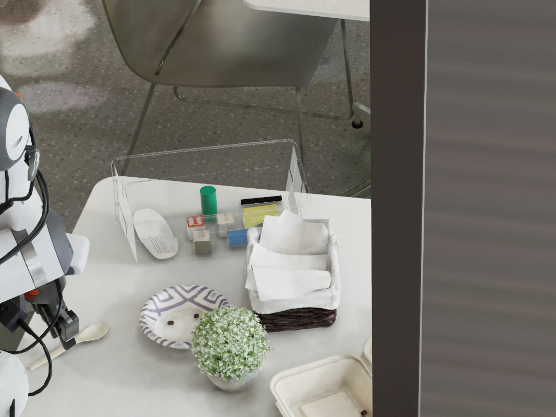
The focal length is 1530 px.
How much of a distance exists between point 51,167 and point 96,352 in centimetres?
170.6

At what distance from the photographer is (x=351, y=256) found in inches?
104.46

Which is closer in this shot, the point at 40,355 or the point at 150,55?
the point at 40,355

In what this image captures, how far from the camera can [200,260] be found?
104.53 inches

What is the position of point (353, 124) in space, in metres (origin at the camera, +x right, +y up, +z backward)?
(0.208, 0.232, -4.224)

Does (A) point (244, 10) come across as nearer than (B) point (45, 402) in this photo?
No

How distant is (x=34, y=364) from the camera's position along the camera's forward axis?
2.457 m

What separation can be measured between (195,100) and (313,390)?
205.7 cm

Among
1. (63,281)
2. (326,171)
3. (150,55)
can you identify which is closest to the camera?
(63,281)

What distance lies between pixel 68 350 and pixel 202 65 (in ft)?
4.599

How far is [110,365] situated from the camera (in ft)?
8.056

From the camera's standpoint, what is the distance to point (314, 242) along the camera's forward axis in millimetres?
2556

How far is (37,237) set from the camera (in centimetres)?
216.6

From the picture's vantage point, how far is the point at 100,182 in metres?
2.842

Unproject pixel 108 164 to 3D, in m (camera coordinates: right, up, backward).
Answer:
(-0.457, 0.118, -4.124)

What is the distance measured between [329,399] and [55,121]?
2.111m

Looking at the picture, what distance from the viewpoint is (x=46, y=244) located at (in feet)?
7.104
